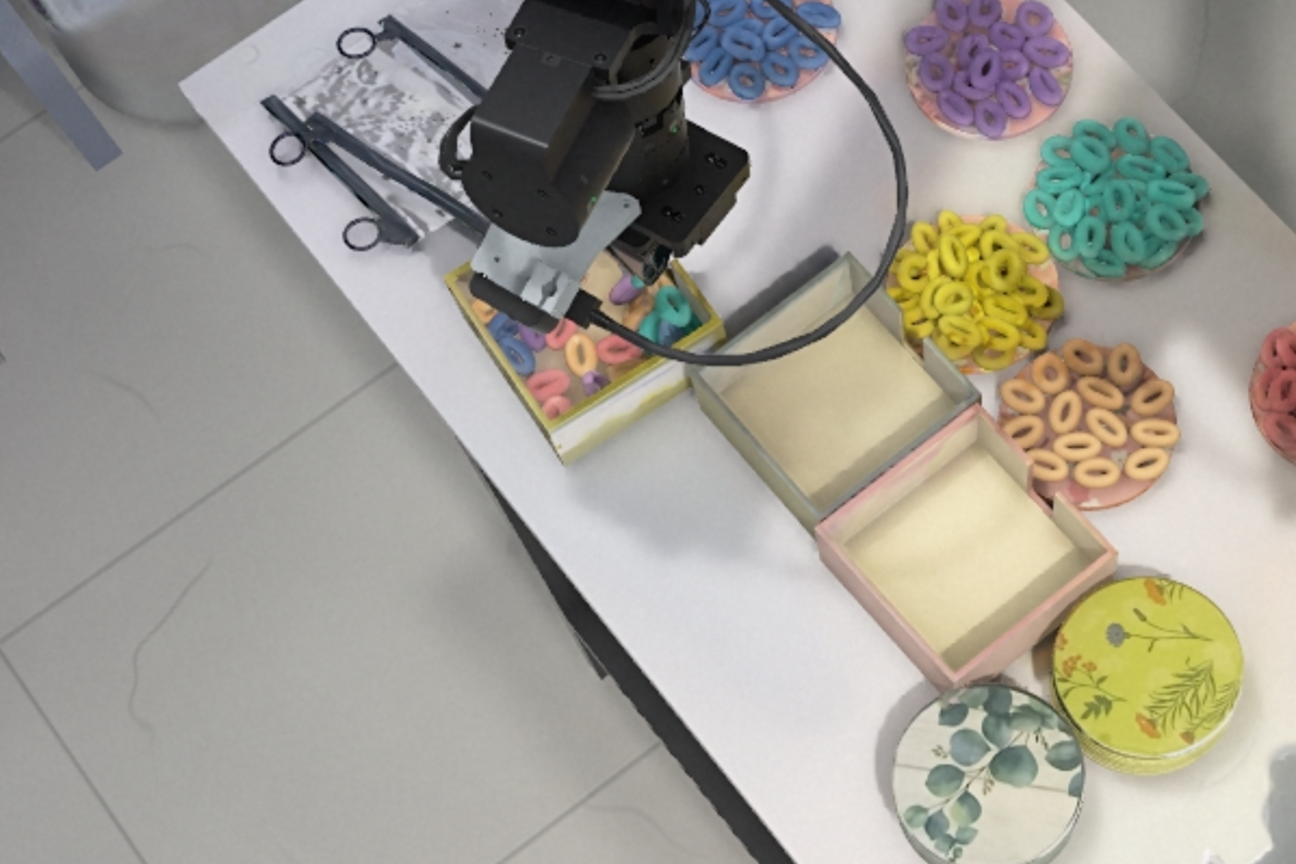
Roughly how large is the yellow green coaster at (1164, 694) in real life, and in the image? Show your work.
Actual size ≈ 10.1 cm
Opposite edges: (1051, 668), (1243, 668)
Apparent size = 1243 - 1051 = 192 px
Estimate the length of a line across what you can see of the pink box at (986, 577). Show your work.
Actual size ≈ 12.3 cm
Opposite edges: (894, 465), (1038, 640)
Apparent size = sqrt((1038 - 894)^2 + (640 - 465)^2) = 227 px
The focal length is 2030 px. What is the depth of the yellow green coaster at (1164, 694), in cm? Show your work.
Depth = focal length * actual size / apparent size = 2030 * 10.1 / 192 = 106.8 cm
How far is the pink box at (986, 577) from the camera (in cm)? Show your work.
Depth = focal length * actual size / apparent size = 2030 * 12.3 / 227 = 110.0 cm
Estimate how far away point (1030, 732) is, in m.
1.063
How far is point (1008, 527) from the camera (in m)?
1.128
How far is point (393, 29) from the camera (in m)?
1.217
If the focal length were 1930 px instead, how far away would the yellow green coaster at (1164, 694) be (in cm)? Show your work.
Depth = focal length * actual size / apparent size = 1930 * 10.1 / 192 = 101.5 cm
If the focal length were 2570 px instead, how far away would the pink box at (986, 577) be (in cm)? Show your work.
Depth = focal length * actual size / apparent size = 2570 * 12.3 / 227 = 139.3 cm
